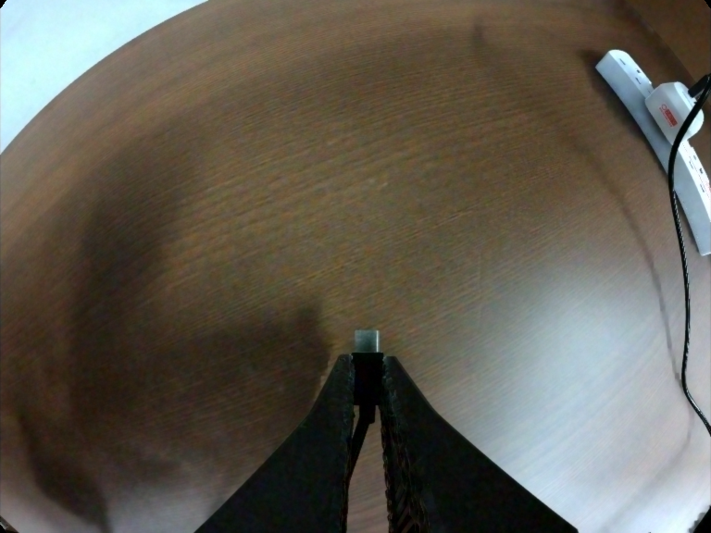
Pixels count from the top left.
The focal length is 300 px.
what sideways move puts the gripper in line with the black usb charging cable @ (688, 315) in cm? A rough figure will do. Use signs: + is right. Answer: +22
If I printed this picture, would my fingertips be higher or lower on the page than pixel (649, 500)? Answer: higher
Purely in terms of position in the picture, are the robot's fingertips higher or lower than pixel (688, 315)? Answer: lower
